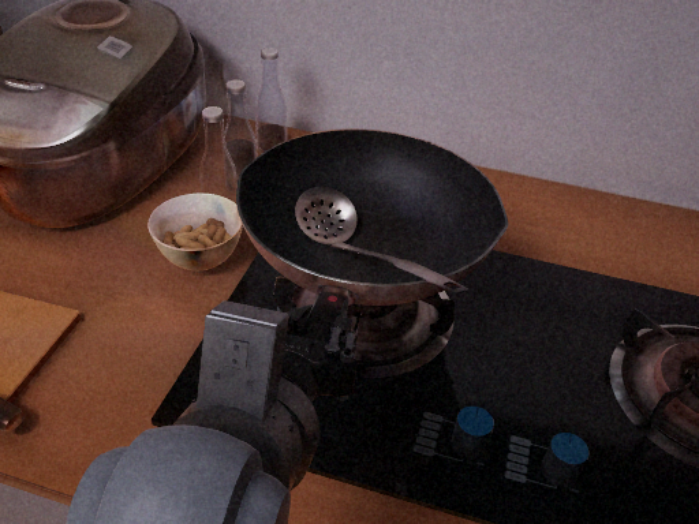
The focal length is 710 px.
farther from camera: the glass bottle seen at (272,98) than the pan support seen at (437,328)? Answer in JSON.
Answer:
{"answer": true}
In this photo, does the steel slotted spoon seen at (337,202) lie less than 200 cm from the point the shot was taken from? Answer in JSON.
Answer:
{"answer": true}
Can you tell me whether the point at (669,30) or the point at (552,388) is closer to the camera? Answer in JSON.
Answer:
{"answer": "point at (552,388)"}
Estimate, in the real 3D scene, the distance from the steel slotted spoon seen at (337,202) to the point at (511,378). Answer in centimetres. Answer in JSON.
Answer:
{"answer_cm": 28.4}
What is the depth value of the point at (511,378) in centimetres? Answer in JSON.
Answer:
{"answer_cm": 79.2}
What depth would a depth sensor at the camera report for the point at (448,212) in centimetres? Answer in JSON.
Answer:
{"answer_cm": 82.7}
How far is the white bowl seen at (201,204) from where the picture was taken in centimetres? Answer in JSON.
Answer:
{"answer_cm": 93.6}
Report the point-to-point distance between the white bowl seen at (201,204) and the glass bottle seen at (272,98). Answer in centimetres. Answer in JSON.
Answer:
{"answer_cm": 23.0}
